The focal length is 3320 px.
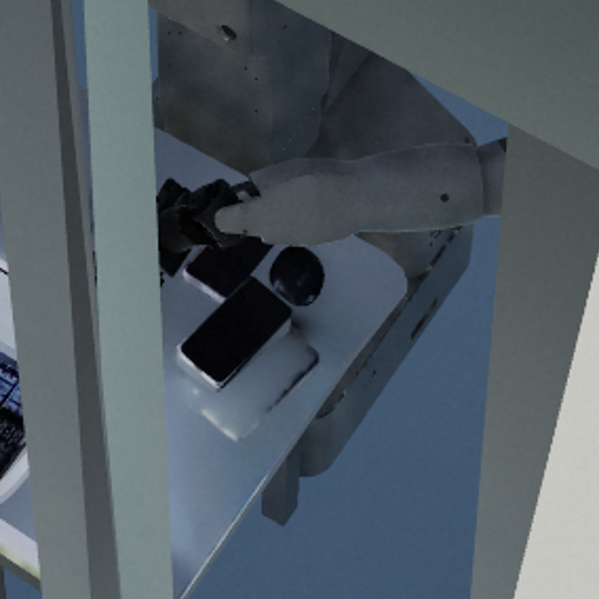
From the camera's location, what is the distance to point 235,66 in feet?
14.282

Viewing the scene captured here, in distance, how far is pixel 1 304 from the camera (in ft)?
13.909

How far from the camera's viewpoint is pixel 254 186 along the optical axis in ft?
13.460

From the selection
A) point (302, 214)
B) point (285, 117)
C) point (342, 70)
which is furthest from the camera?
point (342, 70)

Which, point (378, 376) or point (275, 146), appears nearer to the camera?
point (275, 146)

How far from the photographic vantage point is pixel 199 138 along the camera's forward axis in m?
4.560

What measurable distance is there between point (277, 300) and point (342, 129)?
0.613 m

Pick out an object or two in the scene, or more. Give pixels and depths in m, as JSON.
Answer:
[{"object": "black mouse", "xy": [290, 271], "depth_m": 4.324}, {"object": "black phone", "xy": [233, 346], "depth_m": 4.226}]

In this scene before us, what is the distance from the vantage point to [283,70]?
434.9 centimetres

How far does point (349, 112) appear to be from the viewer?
4.825 meters

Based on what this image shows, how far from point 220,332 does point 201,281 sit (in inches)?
4.48

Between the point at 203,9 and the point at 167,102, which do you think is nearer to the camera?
the point at 203,9

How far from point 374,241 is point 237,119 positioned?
1.592 feet

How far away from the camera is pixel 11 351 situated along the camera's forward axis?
427.5cm

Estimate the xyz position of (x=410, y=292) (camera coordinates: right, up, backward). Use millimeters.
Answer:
(164, 11, -4925)

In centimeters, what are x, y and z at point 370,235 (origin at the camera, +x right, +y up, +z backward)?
(10.3, 9.4, -486.8)

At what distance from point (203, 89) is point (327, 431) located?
0.659 metres

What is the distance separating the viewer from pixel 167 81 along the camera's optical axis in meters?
4.485
